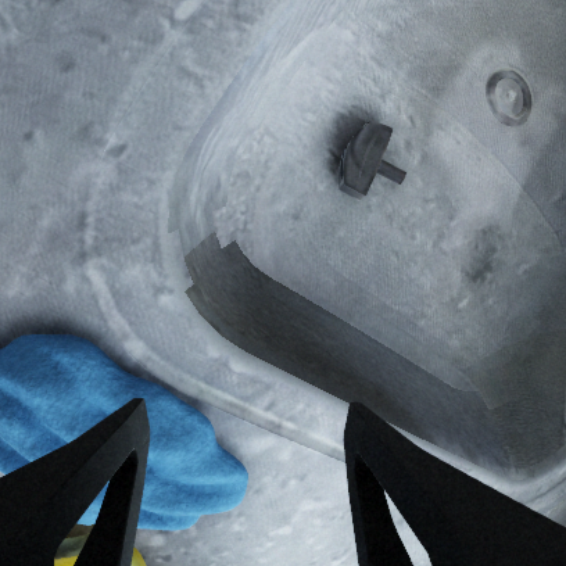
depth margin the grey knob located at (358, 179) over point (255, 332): 4.6 cm.
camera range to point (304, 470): 18.3 cm.
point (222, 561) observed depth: 18.9 cm.
